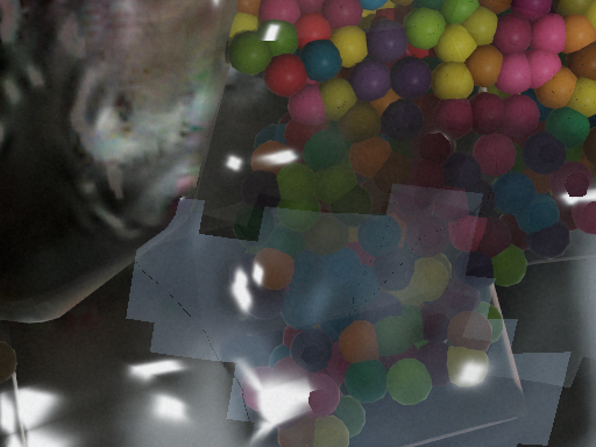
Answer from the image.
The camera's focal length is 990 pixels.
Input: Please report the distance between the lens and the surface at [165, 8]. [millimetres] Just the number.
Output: 146
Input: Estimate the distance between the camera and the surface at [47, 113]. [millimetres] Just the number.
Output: 146
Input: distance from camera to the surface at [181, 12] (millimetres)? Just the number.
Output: 150
